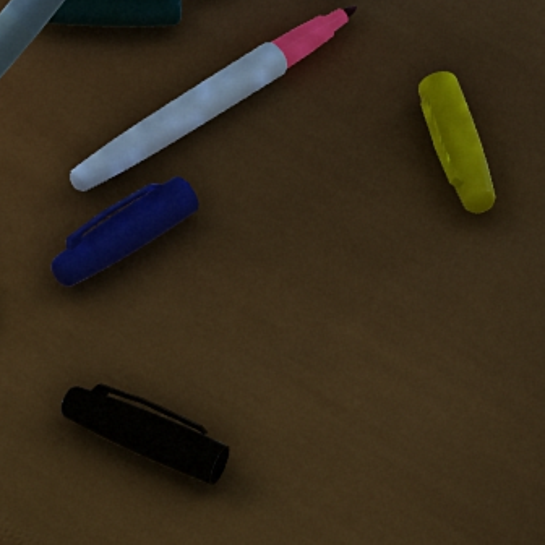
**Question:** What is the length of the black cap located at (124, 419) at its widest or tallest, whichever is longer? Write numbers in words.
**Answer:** Five centimetres

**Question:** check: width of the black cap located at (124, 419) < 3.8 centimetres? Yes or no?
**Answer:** Yes

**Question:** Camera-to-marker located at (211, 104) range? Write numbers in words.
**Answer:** One hundred fifty-three centimetres

